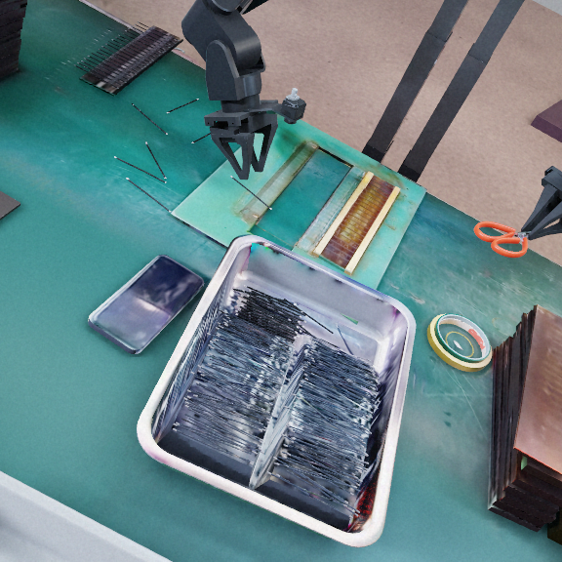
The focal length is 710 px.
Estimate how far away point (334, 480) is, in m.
0.732
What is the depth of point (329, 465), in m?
0.745
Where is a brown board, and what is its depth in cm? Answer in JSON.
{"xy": [535, 420], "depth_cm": 82.2}
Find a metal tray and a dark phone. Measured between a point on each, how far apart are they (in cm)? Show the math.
Metal tray: at (295, 274), depth: about 95.1 cm
Dark phone: at (148, 292), depth: about 87.0 cm
Offset across the image: about 18.5 cm
Depth offset = 95.1 - 87.0 = 8.1 cm
Distance = sqrt(offset across the image^2 + depth offset^2) = sqrt(18.5^2 + 8.1^2) = 20.2 cm
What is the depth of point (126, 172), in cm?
103.0
